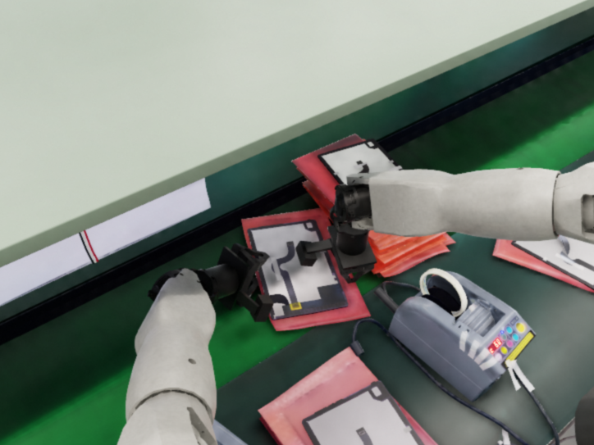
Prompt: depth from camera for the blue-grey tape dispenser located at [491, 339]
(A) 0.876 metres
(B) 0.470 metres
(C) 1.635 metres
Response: (A) 0.876 metres

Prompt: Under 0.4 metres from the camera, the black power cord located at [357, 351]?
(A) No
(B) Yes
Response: (A) No

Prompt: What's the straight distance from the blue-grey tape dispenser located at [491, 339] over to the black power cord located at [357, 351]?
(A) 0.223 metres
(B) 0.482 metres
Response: (A) 0.223 metres

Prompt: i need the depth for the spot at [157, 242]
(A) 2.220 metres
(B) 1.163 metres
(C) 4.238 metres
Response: (B) 1.163 metres

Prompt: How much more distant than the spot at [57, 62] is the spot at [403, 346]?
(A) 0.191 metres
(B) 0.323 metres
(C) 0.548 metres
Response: (B) 0.323 metres

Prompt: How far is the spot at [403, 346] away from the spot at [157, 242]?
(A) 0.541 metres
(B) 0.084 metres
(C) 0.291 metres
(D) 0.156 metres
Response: (A) 0.541 metres

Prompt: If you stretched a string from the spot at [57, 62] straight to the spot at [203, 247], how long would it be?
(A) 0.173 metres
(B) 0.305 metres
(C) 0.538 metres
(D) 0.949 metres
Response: (C) 0.538 metres

